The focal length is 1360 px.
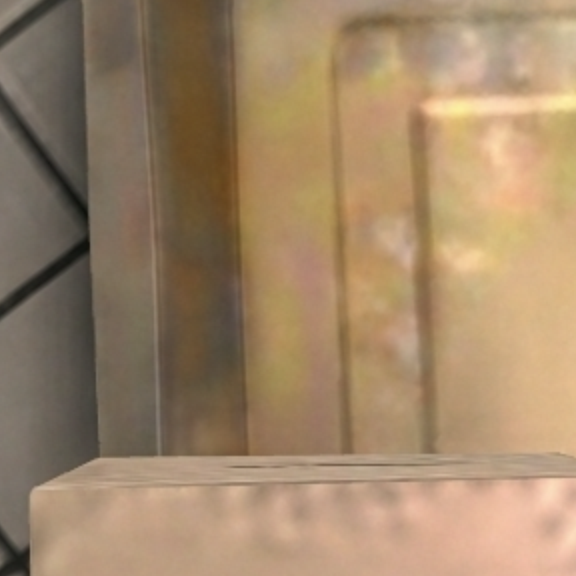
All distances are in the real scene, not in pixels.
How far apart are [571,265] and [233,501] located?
0.406ft

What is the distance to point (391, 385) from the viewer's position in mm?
242

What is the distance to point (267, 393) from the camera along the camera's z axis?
0.243 meters

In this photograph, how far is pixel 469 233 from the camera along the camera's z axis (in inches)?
9.55

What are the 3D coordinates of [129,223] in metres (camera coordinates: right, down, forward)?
(-0.027, -0.011, 0.230)

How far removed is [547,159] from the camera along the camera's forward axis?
0.243 metres

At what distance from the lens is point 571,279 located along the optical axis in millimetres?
242

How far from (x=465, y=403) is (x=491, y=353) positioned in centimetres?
1.0

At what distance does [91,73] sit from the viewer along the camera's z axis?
0.761 feet

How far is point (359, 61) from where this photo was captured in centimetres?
24.4

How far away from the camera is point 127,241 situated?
0.756 ft

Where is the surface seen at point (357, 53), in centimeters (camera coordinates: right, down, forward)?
(1.2, -4.2, 24.4)

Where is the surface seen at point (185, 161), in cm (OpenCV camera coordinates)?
(-1.8, -2.2, 23.5)

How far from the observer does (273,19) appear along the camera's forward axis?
245 mm
